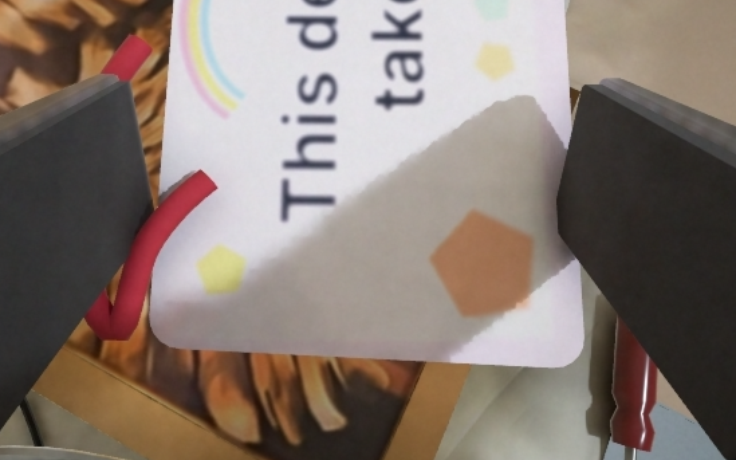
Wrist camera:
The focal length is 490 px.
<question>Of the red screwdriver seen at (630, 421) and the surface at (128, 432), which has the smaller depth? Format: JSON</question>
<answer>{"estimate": "surface at (128, 432)"}</answer>
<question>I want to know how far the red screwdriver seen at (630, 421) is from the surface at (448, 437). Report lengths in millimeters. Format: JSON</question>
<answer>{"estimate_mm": 95}</answer>
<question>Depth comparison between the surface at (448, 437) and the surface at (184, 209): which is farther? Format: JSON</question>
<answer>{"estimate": "surface at (448, 437)"}</answer>
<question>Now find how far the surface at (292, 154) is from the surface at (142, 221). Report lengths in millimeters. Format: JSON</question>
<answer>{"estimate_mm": 31}</answer>
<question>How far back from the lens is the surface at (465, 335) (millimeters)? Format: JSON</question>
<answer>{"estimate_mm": 94}</answer>
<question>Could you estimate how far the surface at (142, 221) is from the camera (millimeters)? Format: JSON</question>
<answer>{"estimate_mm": 89}</answer>
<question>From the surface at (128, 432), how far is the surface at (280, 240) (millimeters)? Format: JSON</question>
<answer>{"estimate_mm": 140}</answer>
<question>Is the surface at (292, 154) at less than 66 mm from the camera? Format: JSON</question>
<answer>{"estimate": false}</answer>
